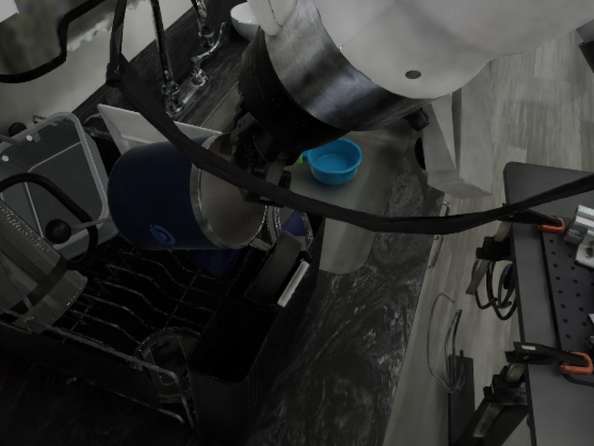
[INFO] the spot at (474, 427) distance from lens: 1187 mm
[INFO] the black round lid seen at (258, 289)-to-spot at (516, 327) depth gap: 1193 mm
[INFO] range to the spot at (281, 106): 256 mm
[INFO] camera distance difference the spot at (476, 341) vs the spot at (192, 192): 1296 mm
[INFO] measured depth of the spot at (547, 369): 689 mm
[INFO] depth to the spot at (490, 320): 1707 mm
